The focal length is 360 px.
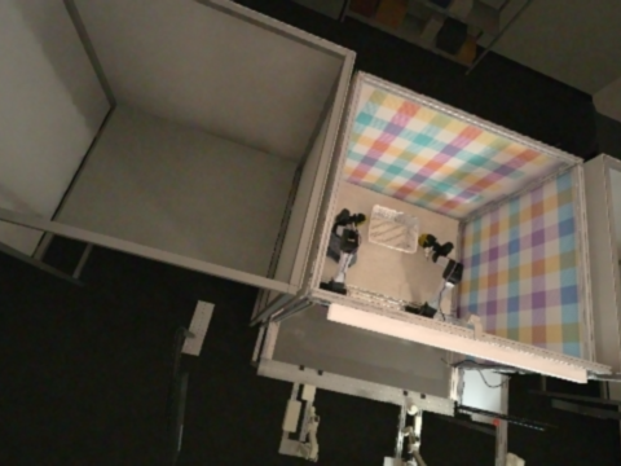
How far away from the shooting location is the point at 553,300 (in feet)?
5.566

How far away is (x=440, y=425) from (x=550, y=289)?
173.2 centimetres

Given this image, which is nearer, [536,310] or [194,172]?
[536,310]

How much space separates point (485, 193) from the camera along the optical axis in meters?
2.249

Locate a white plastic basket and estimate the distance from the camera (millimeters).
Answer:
(391,242), 2408 millimeters

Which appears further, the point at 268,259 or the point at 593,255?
the point at 268,259

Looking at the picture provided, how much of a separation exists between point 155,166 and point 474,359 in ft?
7.396

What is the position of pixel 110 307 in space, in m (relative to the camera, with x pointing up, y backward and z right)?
(-0.525, -2.597, -1.412)

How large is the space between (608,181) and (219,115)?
6.860 feet

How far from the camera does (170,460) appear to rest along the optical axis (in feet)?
3.736

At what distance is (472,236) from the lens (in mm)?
2500

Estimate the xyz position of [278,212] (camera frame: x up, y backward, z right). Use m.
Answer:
(0.130, -2.288, -0.200)

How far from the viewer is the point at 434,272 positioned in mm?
2421

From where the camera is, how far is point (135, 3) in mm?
1550

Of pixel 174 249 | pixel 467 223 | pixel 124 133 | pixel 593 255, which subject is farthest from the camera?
pixel 467 223

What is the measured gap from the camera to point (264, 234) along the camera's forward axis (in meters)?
2.222

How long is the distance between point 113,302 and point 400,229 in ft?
6.885

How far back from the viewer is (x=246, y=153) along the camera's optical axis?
2.360 m
